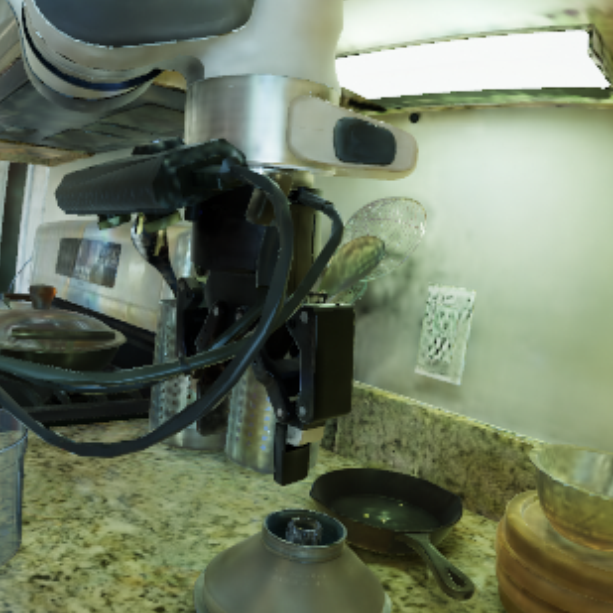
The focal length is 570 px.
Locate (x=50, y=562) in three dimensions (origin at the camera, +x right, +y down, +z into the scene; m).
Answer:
(-0.203, 0.199, 0.382)

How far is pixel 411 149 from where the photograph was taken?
0.278 m

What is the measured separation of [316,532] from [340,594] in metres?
0.043

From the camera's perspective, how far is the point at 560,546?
374mm

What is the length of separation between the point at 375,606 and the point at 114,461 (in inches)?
15.64

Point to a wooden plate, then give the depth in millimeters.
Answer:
[506,582], 391 millimeters

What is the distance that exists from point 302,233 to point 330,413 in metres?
0.095

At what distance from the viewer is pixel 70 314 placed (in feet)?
2.738

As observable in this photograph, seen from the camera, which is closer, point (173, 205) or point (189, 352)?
point (173, 205)

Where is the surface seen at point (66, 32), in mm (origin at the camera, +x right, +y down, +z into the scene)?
(-108, -130, 226)

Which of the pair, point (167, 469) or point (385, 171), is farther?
point (167, 469)

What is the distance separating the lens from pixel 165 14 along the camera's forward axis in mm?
230

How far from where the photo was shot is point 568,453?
45.4 centimetres

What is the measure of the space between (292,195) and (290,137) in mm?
42

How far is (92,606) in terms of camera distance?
13.34 inches

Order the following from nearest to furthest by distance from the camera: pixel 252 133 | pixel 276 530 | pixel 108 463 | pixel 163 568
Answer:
pixel 252 133 < pixel 276 530 < pixel 163 568 < pixel 108 463

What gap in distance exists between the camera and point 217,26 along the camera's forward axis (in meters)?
0.248

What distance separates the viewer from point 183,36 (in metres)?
0.245

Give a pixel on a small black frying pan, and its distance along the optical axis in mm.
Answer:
(385, 504), 591 mm
